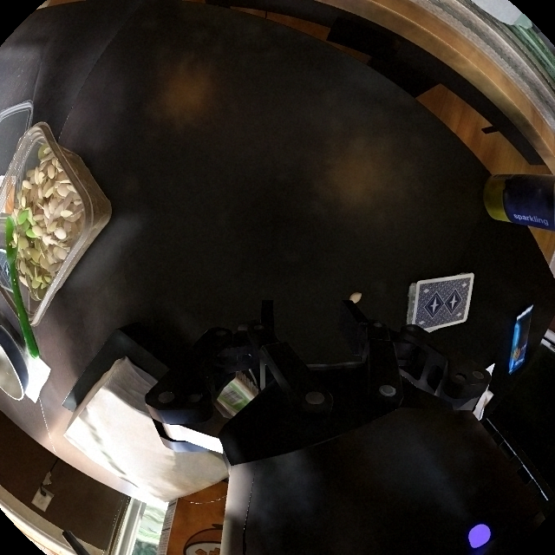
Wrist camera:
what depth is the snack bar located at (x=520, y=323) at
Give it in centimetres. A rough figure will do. approx. 26cm
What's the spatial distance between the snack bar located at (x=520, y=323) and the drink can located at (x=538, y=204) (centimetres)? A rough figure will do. approx. 25cm
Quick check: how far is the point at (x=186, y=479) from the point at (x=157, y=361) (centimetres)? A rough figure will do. approx. 15cm
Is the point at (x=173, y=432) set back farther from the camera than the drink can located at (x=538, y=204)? no
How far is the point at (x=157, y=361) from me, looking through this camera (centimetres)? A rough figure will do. approx. 22cm
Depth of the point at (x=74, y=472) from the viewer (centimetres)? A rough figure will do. approx. 59cm
